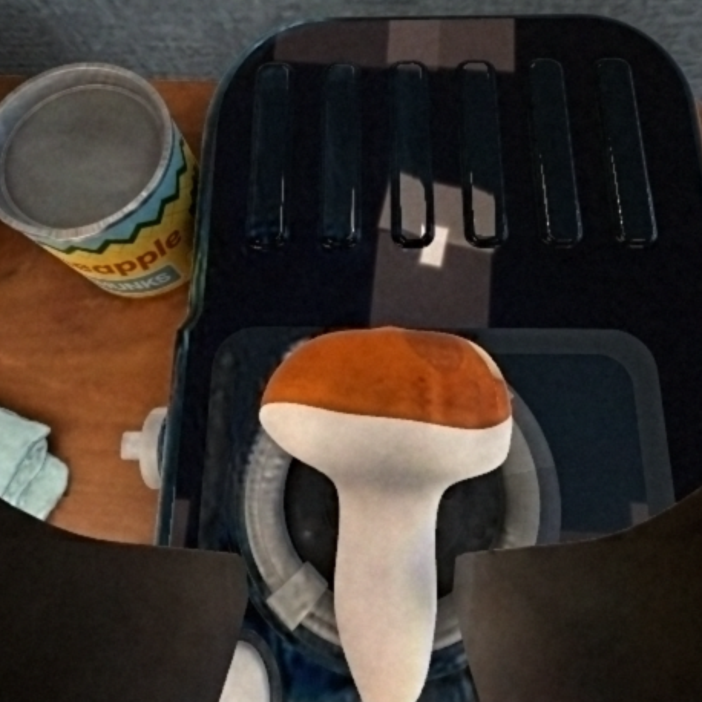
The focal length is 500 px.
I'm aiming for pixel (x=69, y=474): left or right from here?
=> To center on pixel (x=69, y=474), the arm must translate left.
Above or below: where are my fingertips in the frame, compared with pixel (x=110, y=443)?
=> In the frame, the fingertips are below pixel (x=110, y=443).
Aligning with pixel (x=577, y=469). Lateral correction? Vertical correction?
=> To aim the arm at pixel (x=577, y=469), jog it 0.064 meters right and 0.003 meters up.
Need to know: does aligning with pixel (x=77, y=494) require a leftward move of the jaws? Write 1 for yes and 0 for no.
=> 1
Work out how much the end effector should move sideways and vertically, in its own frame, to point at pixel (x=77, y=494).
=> To center pixel (x=77, y=494) on the tool axis, the gripper moves 0.107 meters left and 0.035 meters down.
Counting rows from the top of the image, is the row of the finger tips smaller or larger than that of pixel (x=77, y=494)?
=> The row number is larger for the finger tips.
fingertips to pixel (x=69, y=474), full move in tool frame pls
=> In the gripper's frame, the offset from the fingertips to pixel (x=69, y=474) is 0.111 meters left, 0.028 meters down and 0.084 meters forward.
